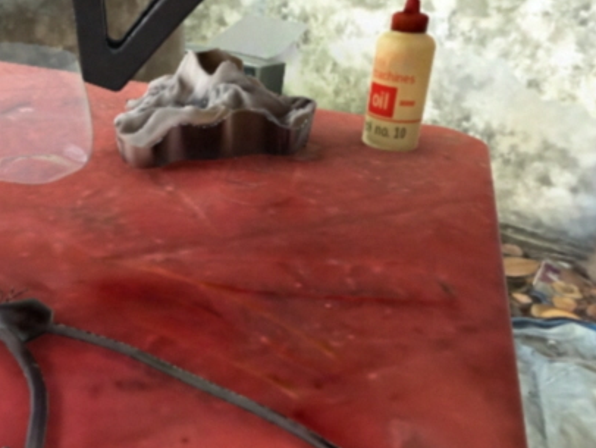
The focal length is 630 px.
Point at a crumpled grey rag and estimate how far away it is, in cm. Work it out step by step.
Pixel: (204, 99)
Opposite edges: (122, 113), (302, 96)
Apparent span = sqrt((302 - 122)**2 + (113 - 96)**2) = 181 px
True span ~ 12.9 cm
Depth = focal length * true span / apparent span = 630 * 12.9 / 181 = 44.9 cm
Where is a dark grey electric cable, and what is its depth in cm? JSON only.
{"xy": [22, 318], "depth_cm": 21.9}
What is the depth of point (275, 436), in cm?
18.6
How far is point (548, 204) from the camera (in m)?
1.800
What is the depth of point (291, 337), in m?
0.232
